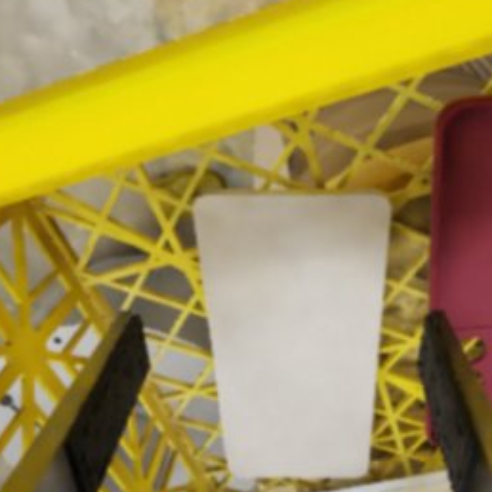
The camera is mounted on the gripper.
Q1. Would a 3 centimetres slot accommodate the white rectangular slab at pixel <300, 357> widthwise? Write 1 for yes and 0 for no.
A1. 0

Q2. The white rectangular slab at pixel <300, 357> is how far from the camera (cm)? Tell me briefly.
A2. Around 21.4 centimetres.

